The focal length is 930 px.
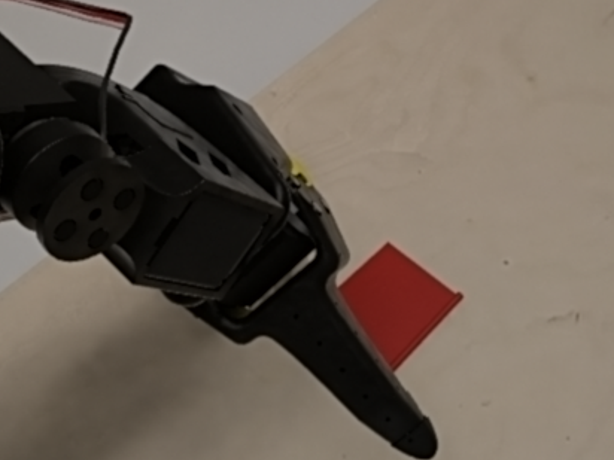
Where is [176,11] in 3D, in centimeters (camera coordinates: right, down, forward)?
(-6.9, -11.5, 50.5)

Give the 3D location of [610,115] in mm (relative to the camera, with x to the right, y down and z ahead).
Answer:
(141, -53, 433)

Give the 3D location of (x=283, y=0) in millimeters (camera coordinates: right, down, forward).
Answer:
(-12, -121, 505)

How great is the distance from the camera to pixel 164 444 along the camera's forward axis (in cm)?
35.2

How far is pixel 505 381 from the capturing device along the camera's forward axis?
359 millimetres

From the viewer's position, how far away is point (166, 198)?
203mm

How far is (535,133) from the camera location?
1.410ft

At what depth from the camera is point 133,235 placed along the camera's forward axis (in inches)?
8.08

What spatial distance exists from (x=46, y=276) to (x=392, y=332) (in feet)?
0.491

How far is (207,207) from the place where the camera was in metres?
0.214

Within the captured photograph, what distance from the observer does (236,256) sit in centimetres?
23.6

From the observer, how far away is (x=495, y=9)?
1.563 ft

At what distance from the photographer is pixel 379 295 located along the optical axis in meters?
0.384
